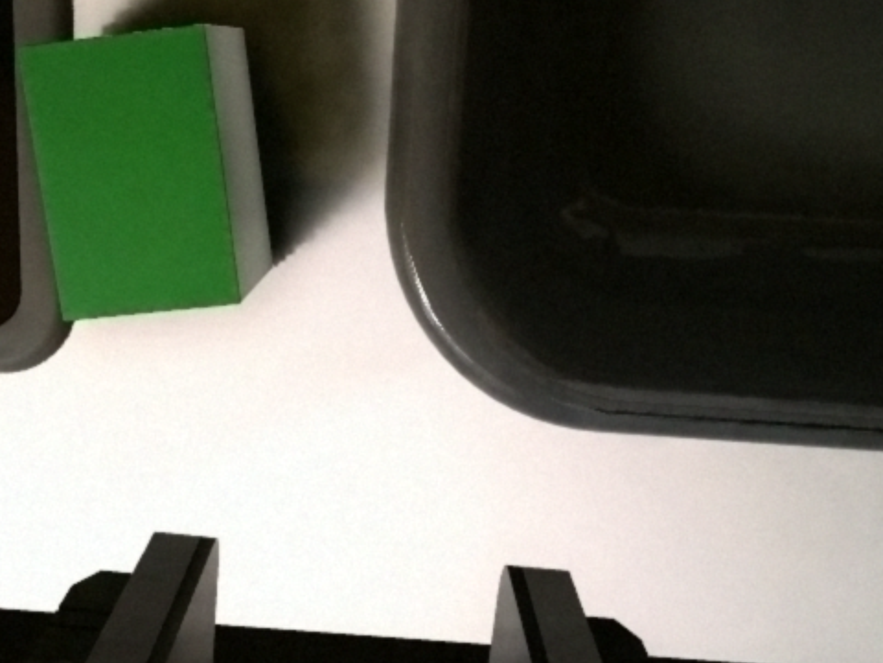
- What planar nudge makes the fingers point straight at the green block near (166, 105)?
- left by 2.8 cm and up by 5.2 cm
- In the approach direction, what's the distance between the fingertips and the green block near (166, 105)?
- 6.6 cm
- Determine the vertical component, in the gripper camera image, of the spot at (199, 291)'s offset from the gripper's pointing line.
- up by 2.7 cm
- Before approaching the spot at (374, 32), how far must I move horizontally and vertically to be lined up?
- right by 0.0 cm and up by 6.1 cm
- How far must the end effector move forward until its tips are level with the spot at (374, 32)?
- 10.1 cm
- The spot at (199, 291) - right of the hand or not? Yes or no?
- no
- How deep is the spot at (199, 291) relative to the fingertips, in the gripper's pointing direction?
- 6.5 cm
